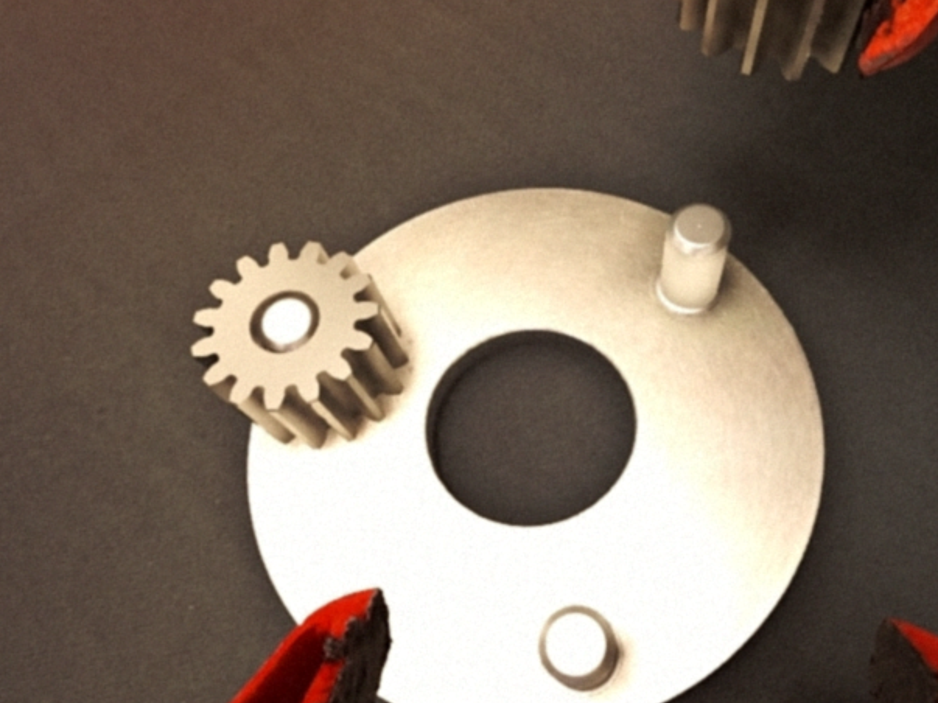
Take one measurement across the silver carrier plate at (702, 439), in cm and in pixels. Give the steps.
True span ~ 13.6 cm
Edge pixels: (247, 461), (824, 461)
Apparent span = 824 - 247 = 577 px
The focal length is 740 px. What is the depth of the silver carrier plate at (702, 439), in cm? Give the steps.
Distance = focal length * true span / apparent span = 740 * 13.6 / 577 = 17.4 cm
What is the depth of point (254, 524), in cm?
17.1
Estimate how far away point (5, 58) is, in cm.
24.6
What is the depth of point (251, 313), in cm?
16.3
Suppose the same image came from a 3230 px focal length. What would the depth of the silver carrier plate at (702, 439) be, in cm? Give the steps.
Distance = focal length * true span / apparent span = 3230 * 13.6 / 577 = 76.1 cm
